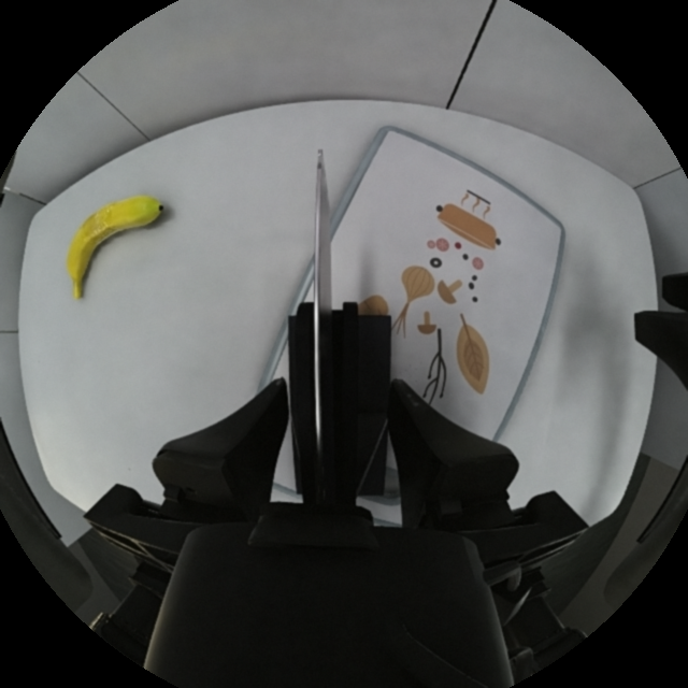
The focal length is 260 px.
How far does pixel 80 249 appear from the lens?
0.188 metres

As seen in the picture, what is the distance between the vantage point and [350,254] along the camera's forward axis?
201 millimetres

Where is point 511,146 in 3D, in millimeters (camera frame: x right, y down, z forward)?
(194, -229, 199)

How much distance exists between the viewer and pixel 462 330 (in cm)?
20.3

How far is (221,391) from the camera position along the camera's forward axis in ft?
0.730

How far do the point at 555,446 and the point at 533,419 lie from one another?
62 millimetres

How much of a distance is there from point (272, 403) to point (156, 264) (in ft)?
0.751

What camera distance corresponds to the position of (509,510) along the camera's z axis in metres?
0.055

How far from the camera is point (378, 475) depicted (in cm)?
20.6

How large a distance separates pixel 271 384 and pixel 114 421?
288mm

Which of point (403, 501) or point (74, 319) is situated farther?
point (74, 319)

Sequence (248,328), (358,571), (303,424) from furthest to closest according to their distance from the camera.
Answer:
1. (248,328)
2. (303,424)
3. (358,571)

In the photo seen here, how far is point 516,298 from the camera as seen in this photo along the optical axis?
0.200 meters

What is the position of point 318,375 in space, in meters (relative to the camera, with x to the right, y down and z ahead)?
(-0.007, 0.009, 0.074)

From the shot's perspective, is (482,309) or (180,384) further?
(180,384)

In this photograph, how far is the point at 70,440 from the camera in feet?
0.773

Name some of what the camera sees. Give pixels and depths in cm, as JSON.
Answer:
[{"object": "knife", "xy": [319, 286], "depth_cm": 7.6}, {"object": "yellow banana", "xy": [124, 213], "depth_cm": 17.9}]

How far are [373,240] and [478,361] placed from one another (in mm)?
135
